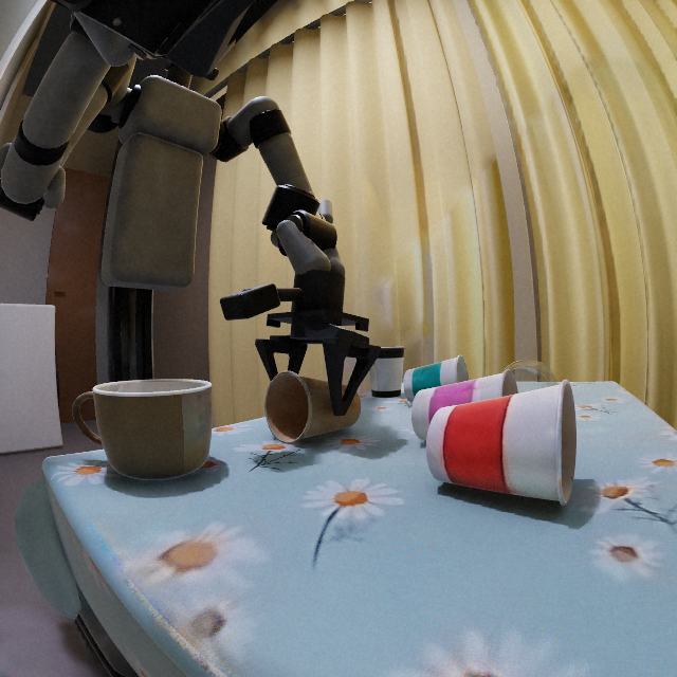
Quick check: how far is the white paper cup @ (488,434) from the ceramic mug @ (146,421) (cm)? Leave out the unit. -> 22.3
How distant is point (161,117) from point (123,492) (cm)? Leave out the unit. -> 60.8
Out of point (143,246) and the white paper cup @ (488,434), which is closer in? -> white paper cup @ (488,434)
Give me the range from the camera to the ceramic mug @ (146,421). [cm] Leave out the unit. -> 21.4
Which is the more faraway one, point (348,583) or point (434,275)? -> point (434,275)
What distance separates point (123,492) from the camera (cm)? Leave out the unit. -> 19.6
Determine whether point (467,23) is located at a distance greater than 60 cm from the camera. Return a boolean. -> True
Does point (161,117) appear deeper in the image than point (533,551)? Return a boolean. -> True
